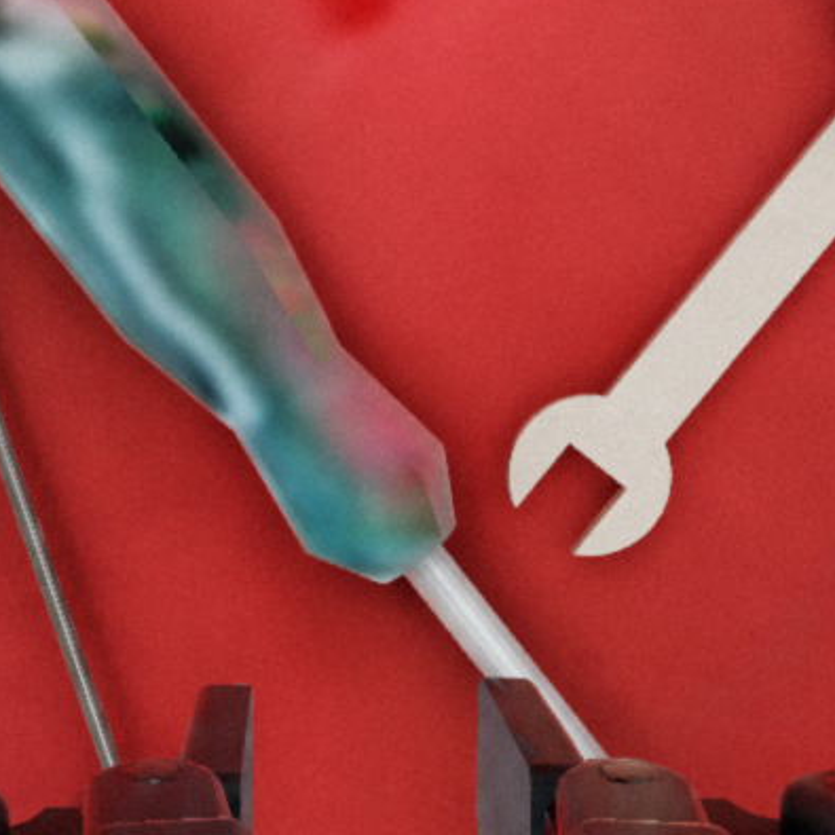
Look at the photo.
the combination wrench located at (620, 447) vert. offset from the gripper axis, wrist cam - up: 1.4 inches
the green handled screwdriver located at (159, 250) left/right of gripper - left
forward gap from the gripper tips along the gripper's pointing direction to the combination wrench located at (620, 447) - 1.5 inches
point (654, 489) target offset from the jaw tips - right: 1.8 inches / up: 1.2 inches / forward: 1.5 inches
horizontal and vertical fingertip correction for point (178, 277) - left: 0.9 inches / up: 2.4 inches
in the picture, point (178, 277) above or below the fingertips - above
